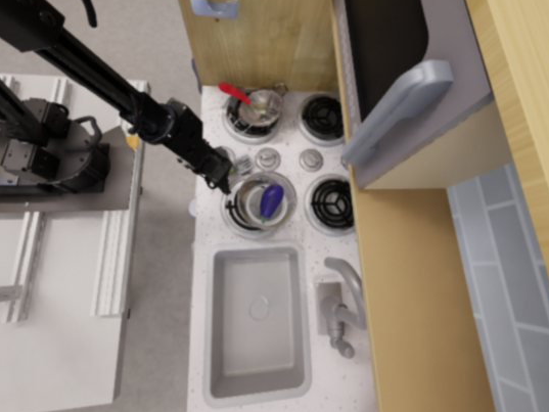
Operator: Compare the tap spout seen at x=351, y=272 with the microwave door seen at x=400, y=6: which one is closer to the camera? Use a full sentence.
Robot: Of the tap spout seen at x=351, y=272 and the microwave door seen at x=400, y=6, the one in front from the camera's view is the microwave door.
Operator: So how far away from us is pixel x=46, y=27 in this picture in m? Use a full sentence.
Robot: The image puts pixel x=46, y=27 at a depth of 0.182 m.
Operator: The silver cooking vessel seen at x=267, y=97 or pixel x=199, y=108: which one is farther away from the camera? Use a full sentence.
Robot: Between the silver cooking vessel seen at x=267, y=97 and pixel x=199, y=108, the greater distance from the camera belongs to pixel x=199, y=108.
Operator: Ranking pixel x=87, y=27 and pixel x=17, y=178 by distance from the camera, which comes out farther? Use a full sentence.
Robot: When pixel x=87, y=27 and pixel x=17, y=178 are compared by camera distance, the farther is pixel x=87, y=27.
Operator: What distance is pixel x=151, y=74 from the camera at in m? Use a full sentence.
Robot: Pixel x=151, y=74 appears at a camera distance of 1.262 m.
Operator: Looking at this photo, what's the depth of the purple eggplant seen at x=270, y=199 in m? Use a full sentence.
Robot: From the look of it, the purple eggplant seen at x=270, y=199 is 0.500 m from the camera.
